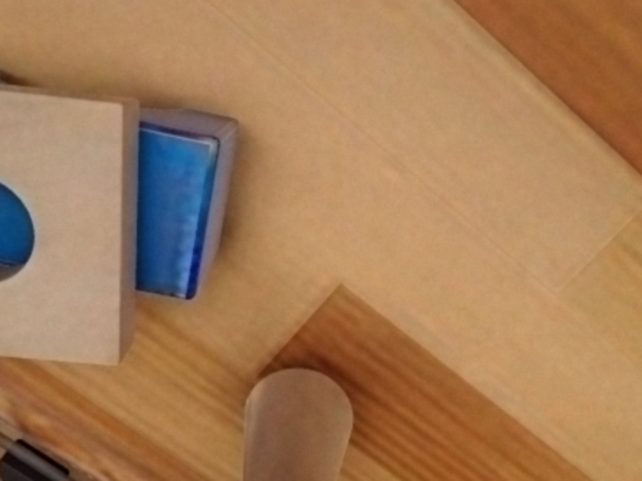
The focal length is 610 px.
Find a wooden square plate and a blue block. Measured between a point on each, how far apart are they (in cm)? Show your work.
Wooden square plate: at (19, 127), depth ≈ 8.9 cm
Blue block: at (172, 164), depth ≈ 10.0 cm
Gap across the image ≈ 2.0 cm
Depth gap = 10.0 − 8.9 = 1.1 cm
Straight-line distance = √(gap across the image² + depth gap²) = √(2.0² + 1.1²) = 2.3 cm
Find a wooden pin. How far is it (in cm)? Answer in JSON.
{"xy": [287, 468], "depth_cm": 10.5}
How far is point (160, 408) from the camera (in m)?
0.14
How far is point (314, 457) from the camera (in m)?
0.11
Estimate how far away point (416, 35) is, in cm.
12.2
